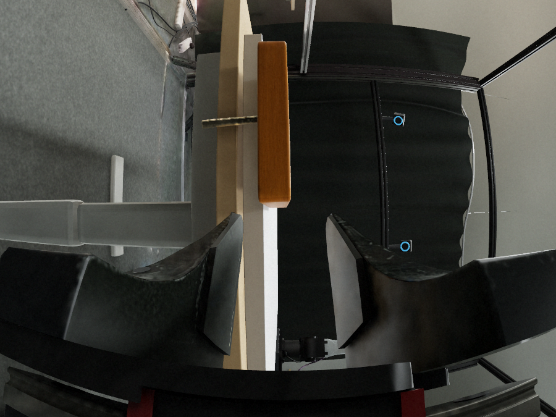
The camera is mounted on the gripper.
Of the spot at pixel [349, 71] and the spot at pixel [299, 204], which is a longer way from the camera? the spot at pixel [299, 204]
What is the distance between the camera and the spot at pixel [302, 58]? 4.8 feet
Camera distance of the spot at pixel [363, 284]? 0.3 feet
